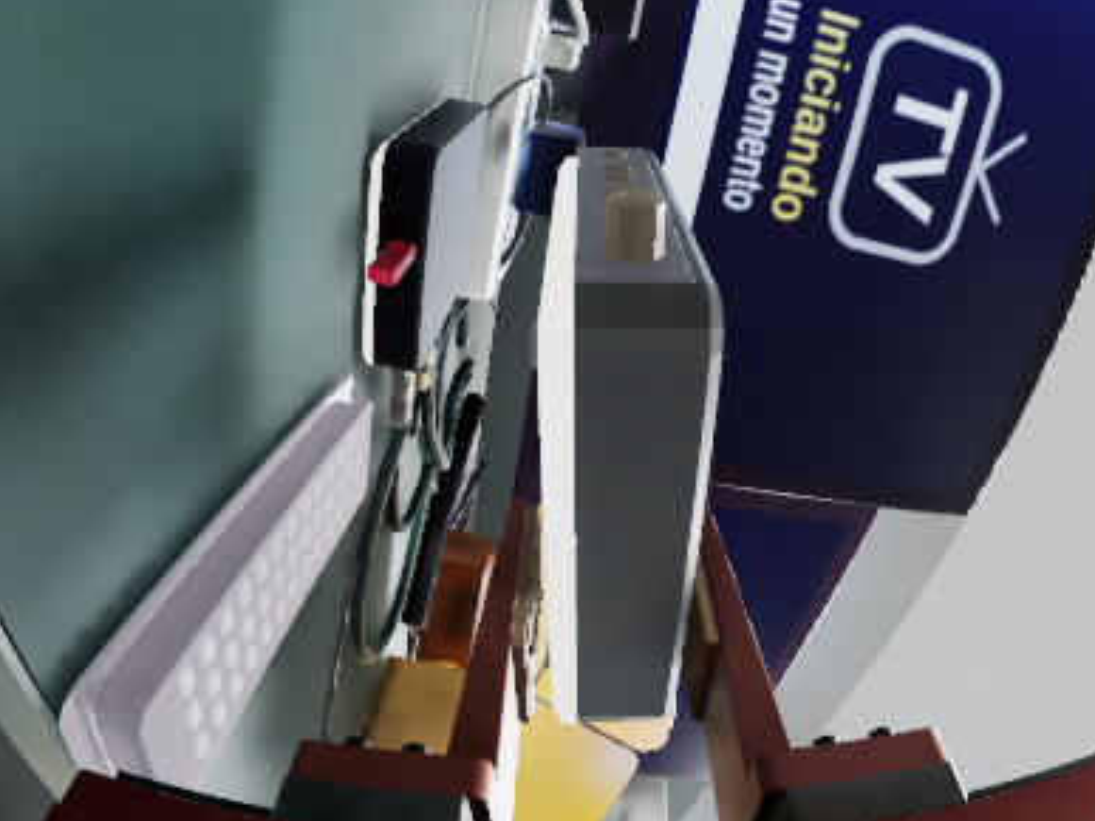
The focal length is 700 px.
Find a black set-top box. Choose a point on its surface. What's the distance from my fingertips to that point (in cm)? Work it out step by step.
Where the fingertips would meet: pixel (607, 546), depth: about 14.3 cm
Black set-top box: pixel (437, 205), depth: about 27.5 cm
Forward = object depth - fingertip depth = 27.5 - 14.3 = 13.2 cm
Right of the fingertips: about -6.4 cm
Down from the fingertips: about -9.5 cm
Straight-line distance = sqrt(forward^2 + right^2 + down^2) = sqrt(13.2^2 + (-6.4)^2 + (-9.5)^2) = 17.5 cm
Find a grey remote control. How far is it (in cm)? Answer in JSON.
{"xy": [188, 672], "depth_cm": 12.3}
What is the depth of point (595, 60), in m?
0.498
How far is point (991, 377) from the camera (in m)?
0.593
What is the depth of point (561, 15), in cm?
42.1
